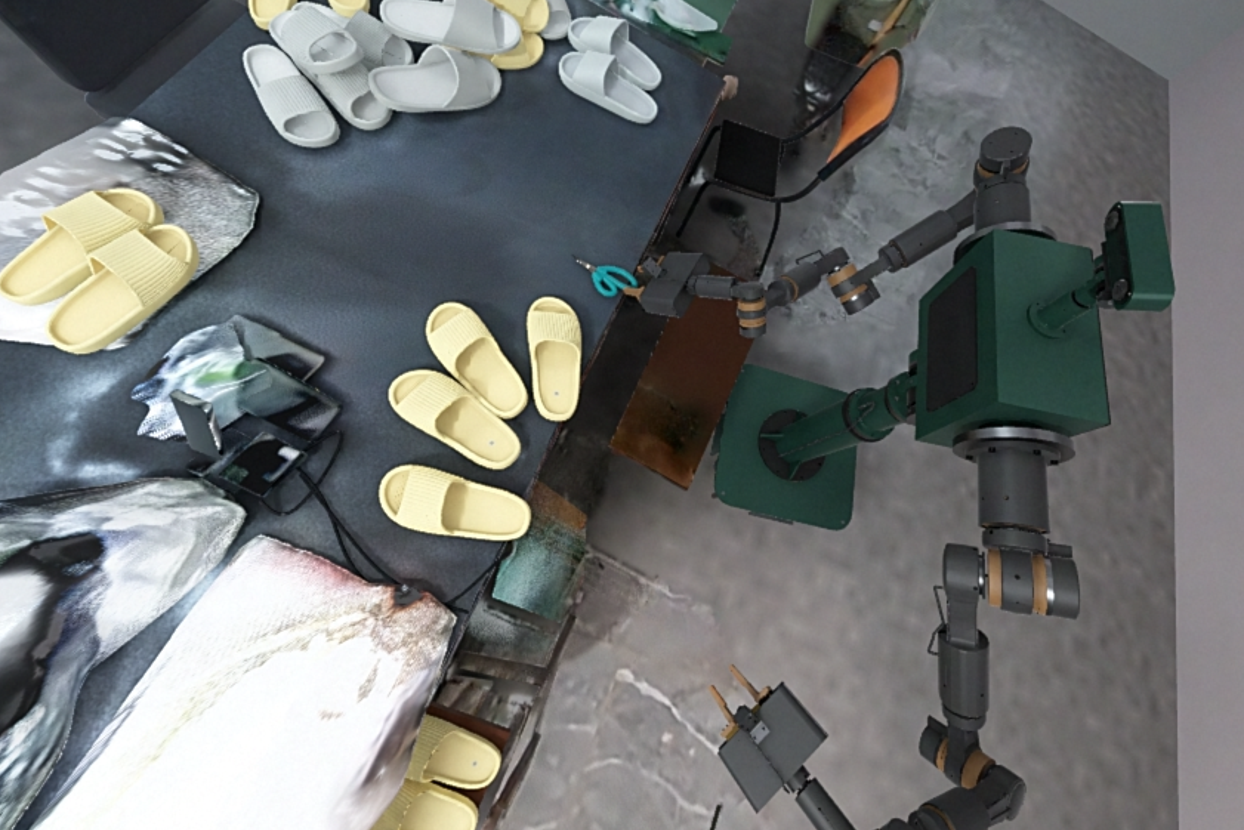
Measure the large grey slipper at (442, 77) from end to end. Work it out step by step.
Actual size ≈ 28.2 cm
Endpoints: (368, 81), (499, 74)
Apparent size = √((499 − 368)² + (81 − 74)²) = 131 px
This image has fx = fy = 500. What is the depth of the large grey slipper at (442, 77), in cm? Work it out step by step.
Distance = focal length × actual size ÷ apparent size = 500 × 28.2 ÷ 131 = 107.6 cm
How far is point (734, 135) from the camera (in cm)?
185.3
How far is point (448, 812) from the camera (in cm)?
103.1
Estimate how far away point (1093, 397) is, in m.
0.755
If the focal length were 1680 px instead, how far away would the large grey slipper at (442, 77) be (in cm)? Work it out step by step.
Distance = focal length × actual size ÷ apparent size = 1680 × 28.2 ÷ 131 = 361.6 cm
